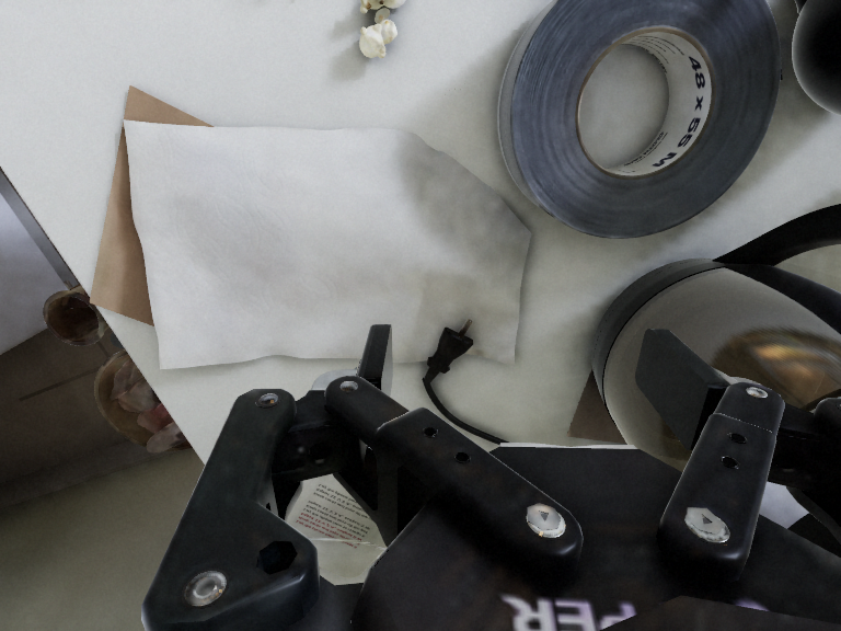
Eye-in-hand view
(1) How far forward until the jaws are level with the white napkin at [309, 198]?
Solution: 6.6 inches
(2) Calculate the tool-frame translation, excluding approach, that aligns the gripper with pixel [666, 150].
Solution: right 4.8 inches; up 2.1 inches
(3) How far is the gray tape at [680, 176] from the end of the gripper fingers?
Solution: 7.5 inches
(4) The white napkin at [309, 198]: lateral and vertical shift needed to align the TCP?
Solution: left 4.4 inches; up 0.9 inches
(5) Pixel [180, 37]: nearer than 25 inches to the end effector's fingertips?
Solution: yep
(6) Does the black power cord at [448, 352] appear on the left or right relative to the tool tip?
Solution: left
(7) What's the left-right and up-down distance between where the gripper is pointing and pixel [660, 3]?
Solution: right 3.7 inches; up 5.1 inches
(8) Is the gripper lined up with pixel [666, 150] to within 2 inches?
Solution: nope
